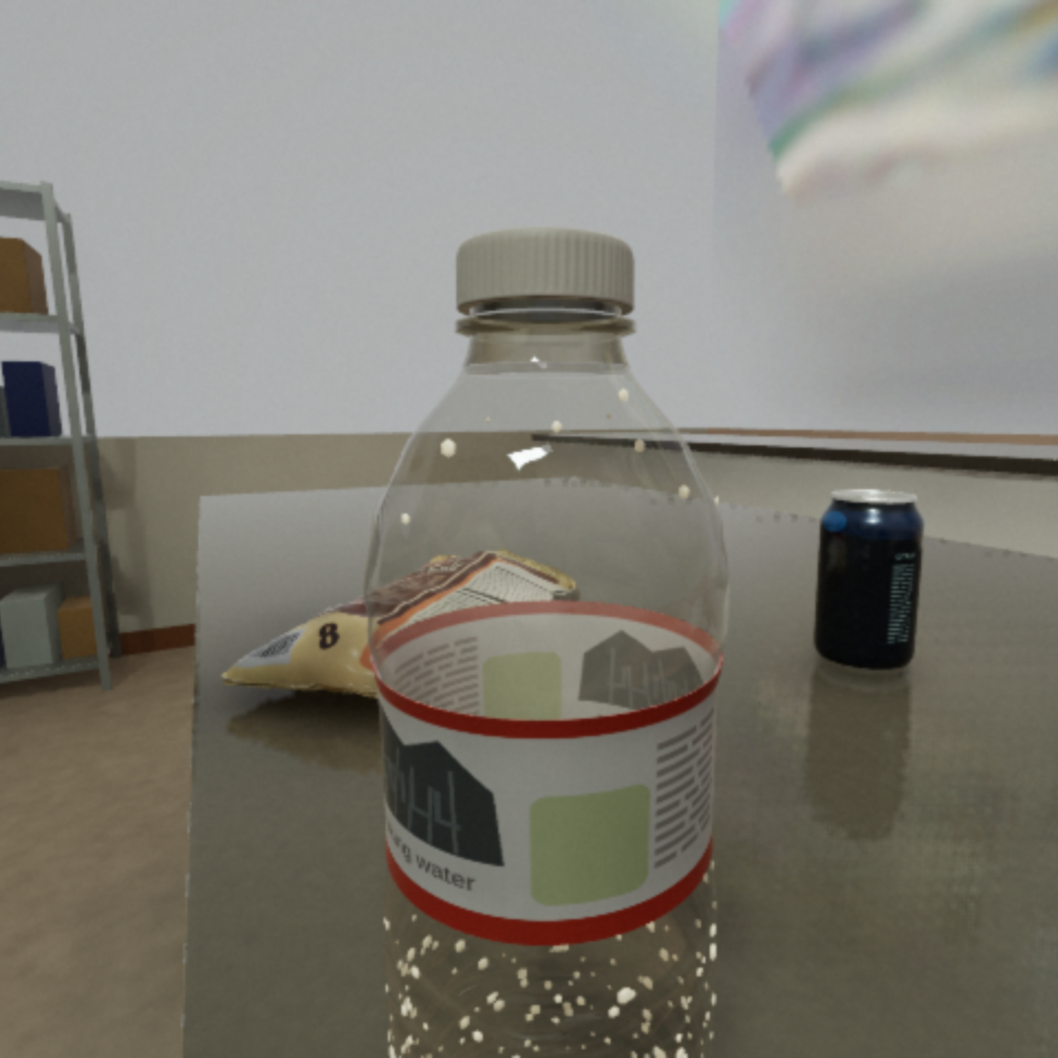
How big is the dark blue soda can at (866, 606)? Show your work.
Physical size ≈ 12.5 cm
Edge pixels: (861, 674), (875, 491)
Size in the image = √((875 − 861)² + (674 − 491)²) = 184 px
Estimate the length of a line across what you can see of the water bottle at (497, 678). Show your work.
Physical size ≈ 5.5 cm
Edge pixels: (375, 678), (718, 678)
Size in the image = 718 − 375 = 343 px
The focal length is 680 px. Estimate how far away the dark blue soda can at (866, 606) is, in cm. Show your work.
Distance = focal length × physical size / size in the image = 680 × 12.5 / 184 = 46.2 cm
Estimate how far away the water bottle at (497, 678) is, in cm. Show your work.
Distance = focal length × physical size / size in the image = 680 × 5.5 / 343 = 10.9 cm
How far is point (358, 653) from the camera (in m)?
0.408
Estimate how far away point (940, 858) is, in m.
0.275
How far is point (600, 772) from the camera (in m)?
0.097
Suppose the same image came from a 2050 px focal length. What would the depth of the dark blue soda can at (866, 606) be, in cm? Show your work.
Distance = focal length × physical size / size in the image = 2050 × 12.5 / 184 = 139.3 cm
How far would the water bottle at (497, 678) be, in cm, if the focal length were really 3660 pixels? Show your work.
Distance = focal length × physical size / size in the image = 3660 × 5.5 / 343 = 58.7 cm
